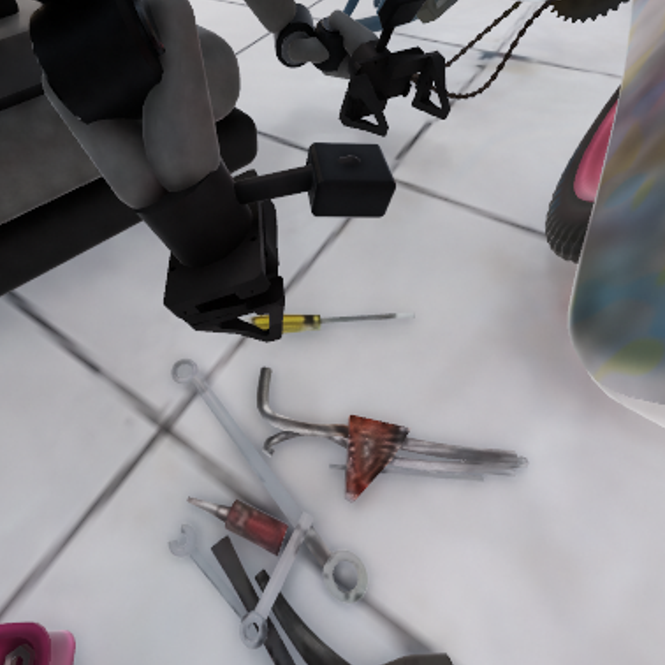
The long silver combination wrench near (x=252, y=454) sits 31.5 cm from the camera.
The distance from the camera to the spot at pixel (x=635, y=400) comes out to 16.1 cm.
The depth of the spot at pixel (x=358, y=90) is 47.0 cm.
How much farther the spot at pixel (x=590, y=261) is than the spot at pixel (x=166, y=95) from the camera: 8.0 cm.
Given the spot at pixel (x=299, y=530) and the spot at pixel (x=187, y=284), the farther one from the lens is the spot at pixel (x=299, y=530).
